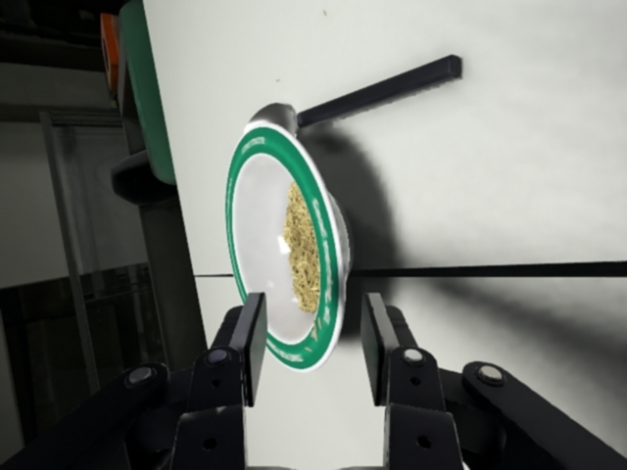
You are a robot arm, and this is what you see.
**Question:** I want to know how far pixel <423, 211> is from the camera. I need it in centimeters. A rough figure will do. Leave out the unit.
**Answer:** 17

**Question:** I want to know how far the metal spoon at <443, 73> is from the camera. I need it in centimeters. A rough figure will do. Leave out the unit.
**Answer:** 14

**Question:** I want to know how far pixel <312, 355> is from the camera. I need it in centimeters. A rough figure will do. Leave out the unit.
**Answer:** 19

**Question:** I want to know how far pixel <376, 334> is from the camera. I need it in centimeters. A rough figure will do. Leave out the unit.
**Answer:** 10

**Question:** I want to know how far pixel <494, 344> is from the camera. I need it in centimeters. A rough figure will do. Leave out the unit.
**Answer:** 15

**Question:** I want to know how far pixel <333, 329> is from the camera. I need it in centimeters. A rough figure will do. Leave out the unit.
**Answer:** 17

